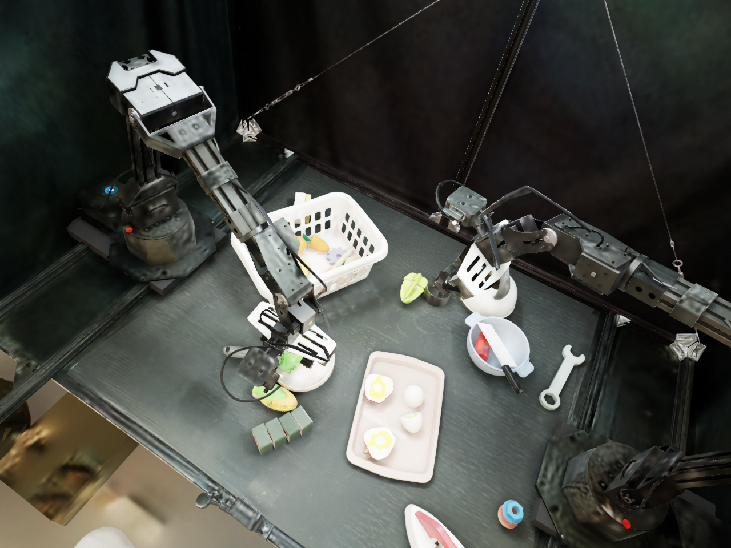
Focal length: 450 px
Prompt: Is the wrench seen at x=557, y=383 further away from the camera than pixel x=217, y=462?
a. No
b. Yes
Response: b.

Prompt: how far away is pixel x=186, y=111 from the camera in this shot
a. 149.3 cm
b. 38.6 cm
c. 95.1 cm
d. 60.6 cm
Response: d.

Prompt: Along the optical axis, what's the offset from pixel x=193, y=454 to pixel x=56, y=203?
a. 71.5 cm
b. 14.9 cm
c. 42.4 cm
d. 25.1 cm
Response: b.

